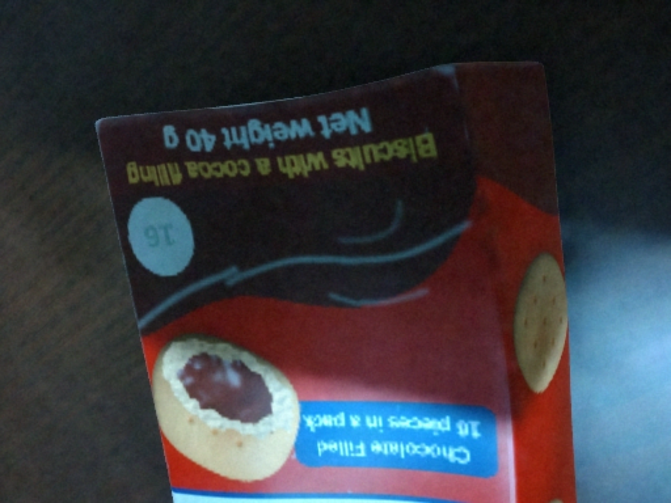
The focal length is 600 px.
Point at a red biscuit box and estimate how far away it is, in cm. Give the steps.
Location: (260, 283)
Endpoints: (135, 316), (564, 278)
Span in pixels = √((564 - 135)² + (316 - 278)²) = 431 px
True span ≈ 6.6 cm
Depth = focal length · true span / span in pixels = 600 · 6.6 / 431 = 9.2 cm
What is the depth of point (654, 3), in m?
0.101
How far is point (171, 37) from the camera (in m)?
0.127
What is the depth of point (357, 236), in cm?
8.0
